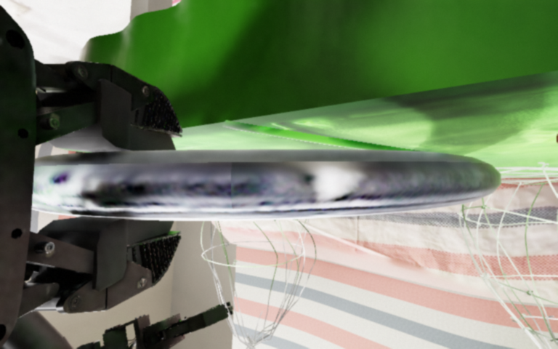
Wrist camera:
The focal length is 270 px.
Prompt: Estimate the distance between the camera and the point at x=387, y=100. Report lengths in inches. Round it.
Response: 6 in

Prompt: Estimate the distance between the camera and the point at x=429, y=346. Report lengths in inches. Round it.
Response: 31 in

Prompt: Estimate the distance between the camera and the point at x=65, y=220. Report lengths in inches. Round it.
Response: 5 in

Prompt: Estimate the distance between the camera and the point at x=508, y=241. Report lengths in inches. Round it.
Response: 28 in

Prompt: Estimate the distance between the camera and the point at x=176, y=88. Report lengths in inches. Round it.
Response: 9 in

Prompt: Estimate the distance between the camera and the point at x=500, y=177. Report lengths in inches. Round it.
Response: 6 in

Prompt: If I'm looking through this camera, how far away is the point at x=220, y=135? Report lengths in inches. Round it.
Response: 10 in

